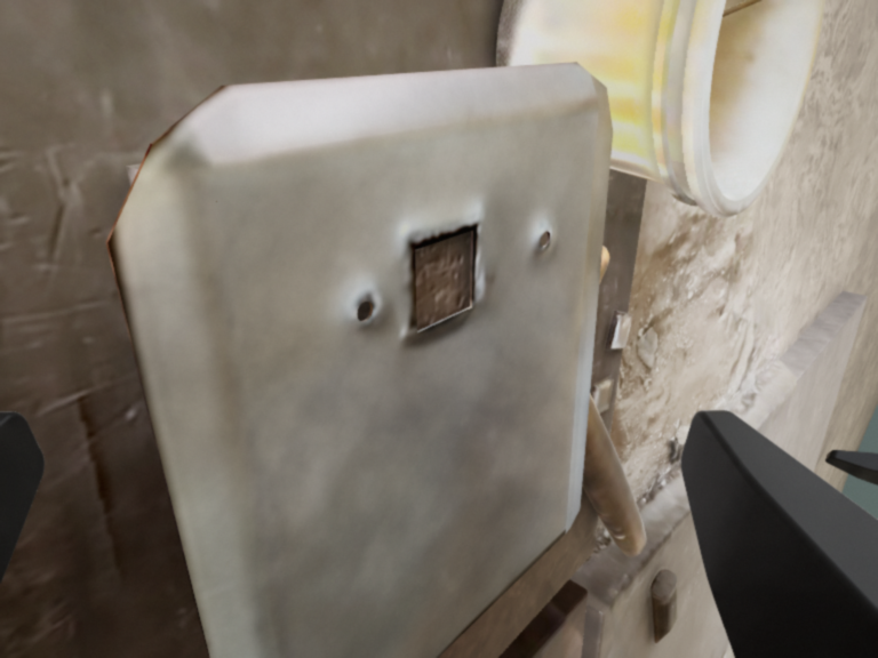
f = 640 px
Question: Looking down the gripper's axis, how far ahead of the tips is the metal plate seen at <282, 221>?
(A) 329 mm
(B) 78 mm
(C) 38 mm
(D) 160 mm
Answer: (C)

Question: sideways offset the metal plate seen at <282, 221> vs gripper
Answer: 16 mm to the left

Question: fingers to the spot at pixel <349, 635> how far
(A) 138 mm
(B) 94 mm
Answer: (B)

Question: how far is the hand from the spot at pixel <162, 299> at the finger tips
(A) 67 mm
(B) 40 mm
(C) 24 mm
(D) 14 mm
Answer: (B)

